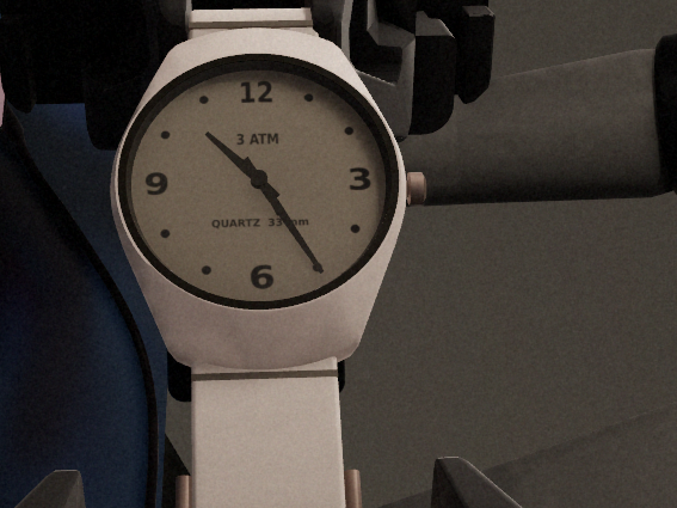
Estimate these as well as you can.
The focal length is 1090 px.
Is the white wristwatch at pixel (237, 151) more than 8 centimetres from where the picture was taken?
Yes

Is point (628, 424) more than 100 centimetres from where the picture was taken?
No

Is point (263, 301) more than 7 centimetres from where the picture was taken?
Yes

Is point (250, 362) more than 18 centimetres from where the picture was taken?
No

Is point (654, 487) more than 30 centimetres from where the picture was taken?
Yes

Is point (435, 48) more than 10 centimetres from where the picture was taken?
Yes

